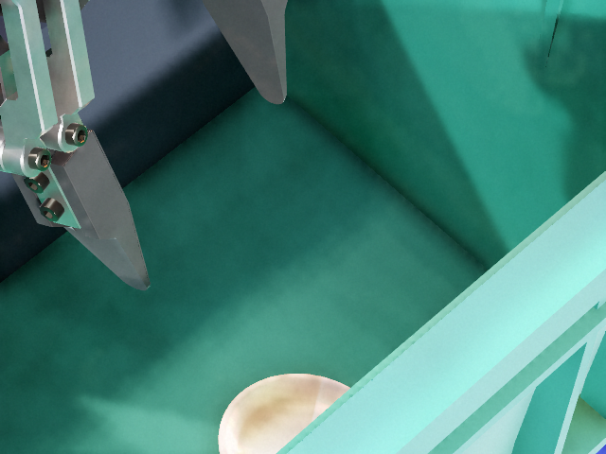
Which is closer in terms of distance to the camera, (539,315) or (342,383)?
(539,315)

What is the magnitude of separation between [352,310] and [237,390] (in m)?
0.045

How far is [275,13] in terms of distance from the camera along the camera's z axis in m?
0.611

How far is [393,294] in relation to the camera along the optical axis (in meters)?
0.724

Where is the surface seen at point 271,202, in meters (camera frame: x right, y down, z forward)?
(-0.010, -0.008, 0.739)

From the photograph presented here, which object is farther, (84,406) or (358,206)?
(358,206)

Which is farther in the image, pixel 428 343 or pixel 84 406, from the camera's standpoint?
pixel 84 406

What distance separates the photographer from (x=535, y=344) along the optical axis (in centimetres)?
53.1

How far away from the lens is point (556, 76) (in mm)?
648

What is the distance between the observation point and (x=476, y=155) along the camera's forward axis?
2.296 ft

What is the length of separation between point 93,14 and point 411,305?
0.141 meters

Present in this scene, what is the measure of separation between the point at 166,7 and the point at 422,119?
8.6 centimetres

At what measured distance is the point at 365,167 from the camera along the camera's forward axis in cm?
74.9

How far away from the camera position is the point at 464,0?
0.660 meters

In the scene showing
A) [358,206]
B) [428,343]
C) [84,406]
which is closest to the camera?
[428,343]

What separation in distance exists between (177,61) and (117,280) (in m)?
0.069

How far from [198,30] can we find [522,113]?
10.4 cm

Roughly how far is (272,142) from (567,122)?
0.127 metres

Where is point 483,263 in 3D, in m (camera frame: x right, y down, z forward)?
(0.056, 0.011, 0.731)

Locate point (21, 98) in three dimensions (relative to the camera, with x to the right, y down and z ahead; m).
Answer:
(-0.063, -0.029, 0.529)

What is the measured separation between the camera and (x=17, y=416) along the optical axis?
69.3 cm

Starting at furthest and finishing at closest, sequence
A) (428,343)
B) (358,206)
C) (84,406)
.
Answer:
(358,206) → (84,406) → (428,343)

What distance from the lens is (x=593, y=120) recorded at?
0.647 meters
